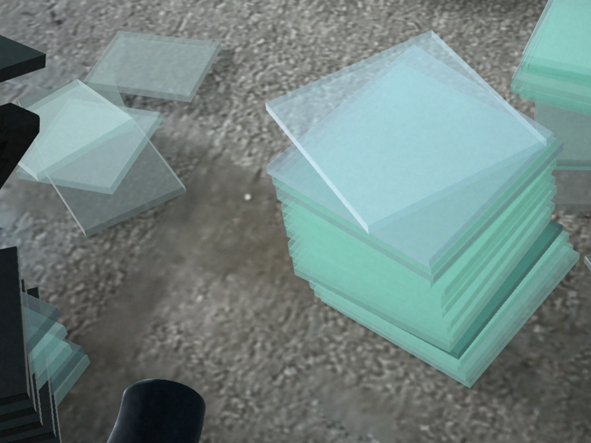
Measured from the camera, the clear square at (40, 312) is 604mm away.
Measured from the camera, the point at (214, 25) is 817mm away.
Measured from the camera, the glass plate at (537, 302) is 640mm away.
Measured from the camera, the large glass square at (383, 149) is 585mm away.
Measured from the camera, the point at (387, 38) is 791mm away.
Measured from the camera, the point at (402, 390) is 620mm away.
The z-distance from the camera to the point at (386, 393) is 620mm.
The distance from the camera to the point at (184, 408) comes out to 571mm.
